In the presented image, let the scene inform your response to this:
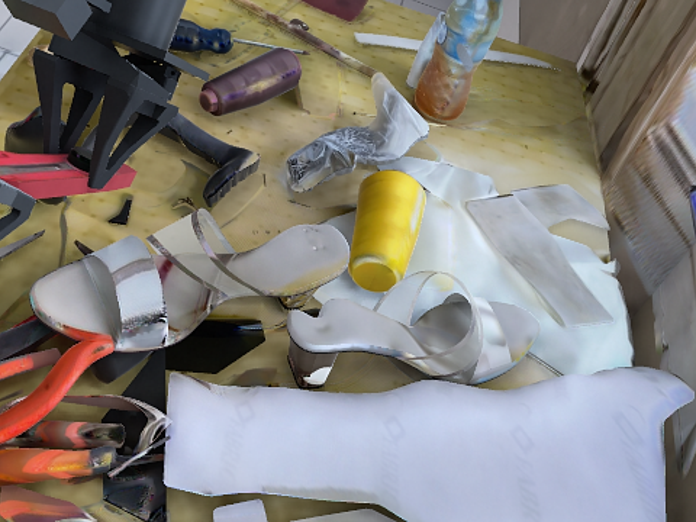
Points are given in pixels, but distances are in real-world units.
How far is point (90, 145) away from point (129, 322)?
9.65 inches

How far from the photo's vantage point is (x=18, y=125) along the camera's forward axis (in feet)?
2.252

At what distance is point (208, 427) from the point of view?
25.54 inches

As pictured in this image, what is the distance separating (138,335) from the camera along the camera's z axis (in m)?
0.657

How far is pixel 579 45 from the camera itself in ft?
4.738

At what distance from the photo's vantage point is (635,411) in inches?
31.29

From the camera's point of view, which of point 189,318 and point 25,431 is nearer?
point 25,431

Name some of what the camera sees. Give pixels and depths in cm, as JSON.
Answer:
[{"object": "water bottle", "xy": [476, 22], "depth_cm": 96.6}, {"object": "white lining sheet", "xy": [534, 438], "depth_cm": 73.6}, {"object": "white sandal", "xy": [495, 347], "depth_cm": 78.1}, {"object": "maroon thread cone", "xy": [270, 65], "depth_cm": 96.4}, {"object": "orange pliers", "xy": [116, 366], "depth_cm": 66.8}]

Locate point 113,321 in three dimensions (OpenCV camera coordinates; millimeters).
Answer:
(-181, 47, 669)

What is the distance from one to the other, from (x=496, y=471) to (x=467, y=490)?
3.4cm

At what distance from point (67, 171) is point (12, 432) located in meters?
0.182

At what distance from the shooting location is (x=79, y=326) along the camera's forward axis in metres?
0.651

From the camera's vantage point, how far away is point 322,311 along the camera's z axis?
71.3cm

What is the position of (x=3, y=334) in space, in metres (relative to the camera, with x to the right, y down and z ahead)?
(-0.266, 0.057, 0.667)

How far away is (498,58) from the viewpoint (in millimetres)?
1194

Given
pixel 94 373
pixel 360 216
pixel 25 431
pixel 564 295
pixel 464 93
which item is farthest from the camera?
pixel 464 93

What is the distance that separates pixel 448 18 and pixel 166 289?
48.9 cm

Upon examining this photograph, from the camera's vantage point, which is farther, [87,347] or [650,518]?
[650,518]
